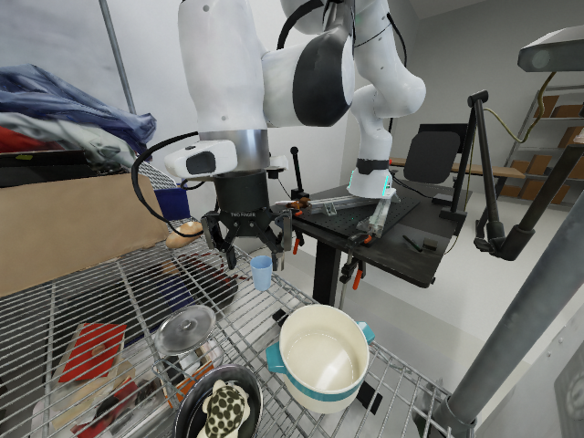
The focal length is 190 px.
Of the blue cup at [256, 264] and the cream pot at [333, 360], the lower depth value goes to the cream pot.
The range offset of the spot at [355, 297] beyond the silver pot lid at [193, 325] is 1.02m.
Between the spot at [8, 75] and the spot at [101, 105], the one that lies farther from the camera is the spot at [101, 105].
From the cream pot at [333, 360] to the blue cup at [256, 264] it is 0.24m.
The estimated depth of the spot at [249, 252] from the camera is 1.85m.
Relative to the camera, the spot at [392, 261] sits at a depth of 0.50m.
